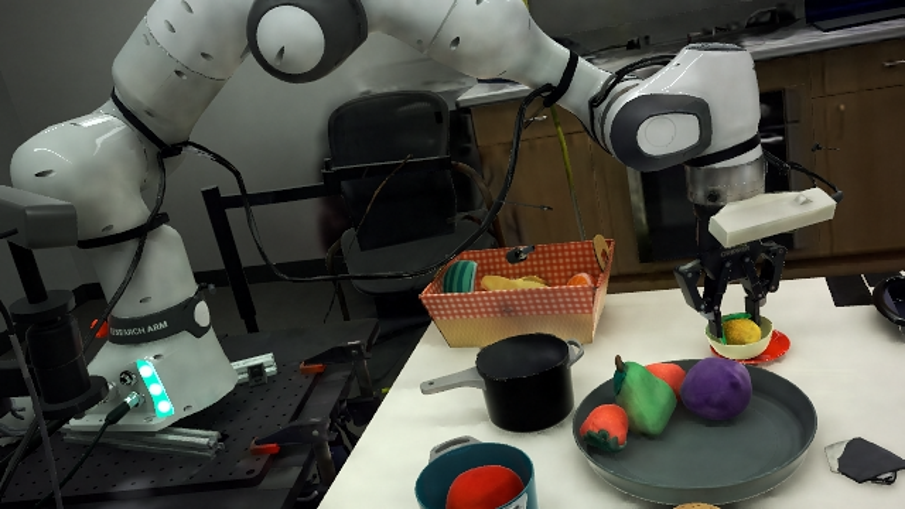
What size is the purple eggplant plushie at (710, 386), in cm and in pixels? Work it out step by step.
Physical span ≈ 7.1 cm
Edge pixels: (683, 381), (750, 395)
Span in pixels = √((750 − 683)² + (395 − 381)²) = 68 px
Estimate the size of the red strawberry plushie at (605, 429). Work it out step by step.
Physical span ≈ 5.0 cm
Edge pixels: (598, 448), (615, 404)
Span in pixels = √((615 − 598)² + (448 − 404)²) = 47 px
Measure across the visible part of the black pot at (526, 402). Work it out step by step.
Physical span ≈ 11.3 cm
Edge pixels: (492, 423), (507, 337)
Span in pixels = √((507 − 492)² + (423 − 337)²) = 87 px
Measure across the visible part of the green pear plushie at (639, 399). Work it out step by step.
Physical span ≈ 6.9 cm
Edge pixels: (612, 386), (670, 415)
Span in pixels = √((670 − 612)² + (415 − 386)²) = 65 px
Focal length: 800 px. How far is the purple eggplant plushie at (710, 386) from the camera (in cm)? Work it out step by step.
Depth = focal length × physical span / span in pixels = 800 × 7.1 / 68 = 83.5 cm
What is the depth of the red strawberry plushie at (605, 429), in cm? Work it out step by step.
Depth = focal length × physical span / span in pixels = 800 × 5.0 / 47 = 85.1 cm
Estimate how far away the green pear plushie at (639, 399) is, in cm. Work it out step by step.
Depth = focal length × physical span / span in pixels = 800 × 6.9 / 65 = 84.9 cm
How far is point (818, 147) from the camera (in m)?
0.97
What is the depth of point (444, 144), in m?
2.69
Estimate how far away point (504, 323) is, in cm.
115.2
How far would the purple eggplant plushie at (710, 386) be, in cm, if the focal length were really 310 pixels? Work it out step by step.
Depth = focal length × physical span / span in pixels = 310 × 7.1 / 68 = 32.4 cm
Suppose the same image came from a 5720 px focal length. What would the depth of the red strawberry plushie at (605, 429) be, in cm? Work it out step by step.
Depth = focal length × physical span / span in pixels = 5720 × 5.0 / 47 = 608.5 cm
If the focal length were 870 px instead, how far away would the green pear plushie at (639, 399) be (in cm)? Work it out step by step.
Depth = focal length × physical span / span in pixels = 870 × 6.9 / 65 = 92.4 cm
